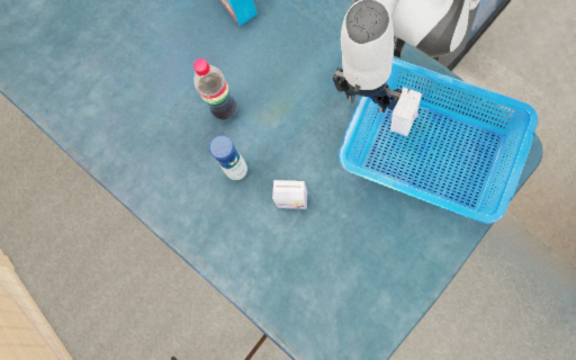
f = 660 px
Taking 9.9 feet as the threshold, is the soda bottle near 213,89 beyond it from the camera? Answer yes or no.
No.
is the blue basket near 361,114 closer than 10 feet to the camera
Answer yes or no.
Yes.
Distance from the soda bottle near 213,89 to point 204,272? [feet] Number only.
1.3
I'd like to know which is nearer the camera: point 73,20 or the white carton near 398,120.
white carton near 398,120
